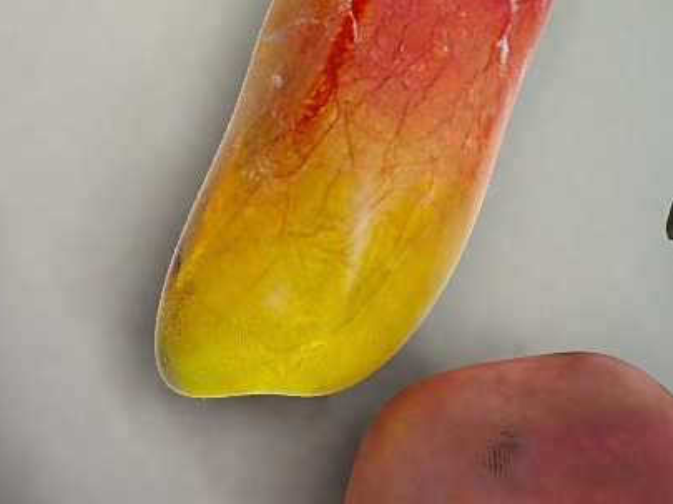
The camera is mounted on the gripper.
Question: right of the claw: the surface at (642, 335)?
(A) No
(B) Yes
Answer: (B) Yes

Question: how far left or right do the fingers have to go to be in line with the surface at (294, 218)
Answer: 0.002 metres to the left.

